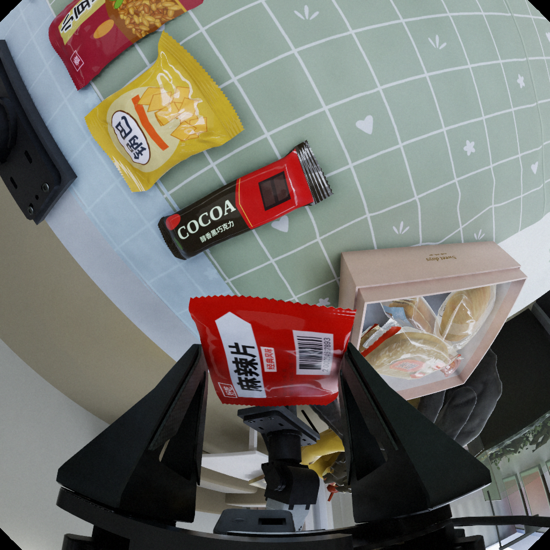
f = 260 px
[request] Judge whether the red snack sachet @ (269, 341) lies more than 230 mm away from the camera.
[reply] No.
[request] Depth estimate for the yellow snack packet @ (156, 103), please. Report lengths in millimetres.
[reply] 125
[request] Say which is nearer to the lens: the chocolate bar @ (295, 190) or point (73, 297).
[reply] chocolate bar @ (295, 190)
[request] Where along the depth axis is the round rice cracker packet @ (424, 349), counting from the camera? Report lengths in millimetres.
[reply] 192
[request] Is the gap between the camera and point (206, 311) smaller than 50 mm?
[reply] No.
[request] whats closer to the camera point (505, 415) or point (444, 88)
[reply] point (444, 88)
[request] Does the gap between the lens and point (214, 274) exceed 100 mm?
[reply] Yes.
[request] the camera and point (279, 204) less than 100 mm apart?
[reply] No.
